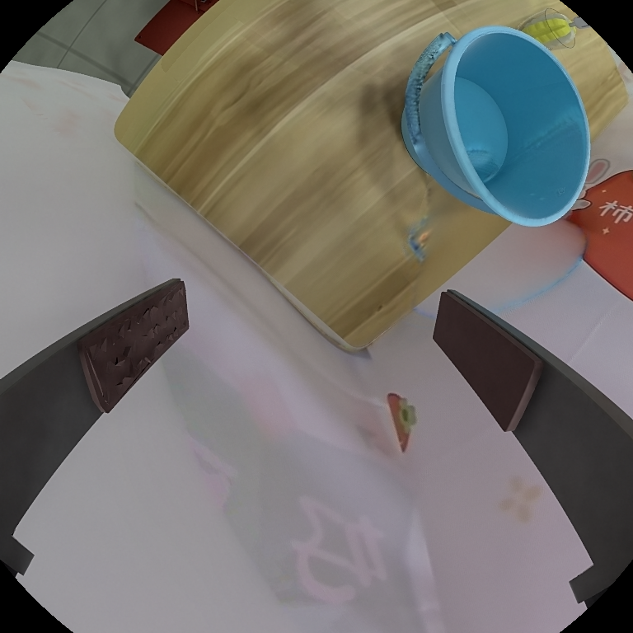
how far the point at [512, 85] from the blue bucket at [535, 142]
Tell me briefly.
Roughly 79 millimetres in a straight line.
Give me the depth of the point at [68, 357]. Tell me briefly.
Maybe 41 millimetres.
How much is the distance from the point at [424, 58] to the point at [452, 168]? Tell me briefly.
About 111 millimetres, straight-line.
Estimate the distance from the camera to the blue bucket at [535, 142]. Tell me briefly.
Estimated at 220 millimetres.
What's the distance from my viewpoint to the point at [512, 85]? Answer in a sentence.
It's roughly 186 millimetres from the lens.
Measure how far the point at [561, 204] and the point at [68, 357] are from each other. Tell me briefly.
About 369 millimetres, straight-line.
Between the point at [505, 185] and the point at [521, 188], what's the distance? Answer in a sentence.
I get 26 millimetres.
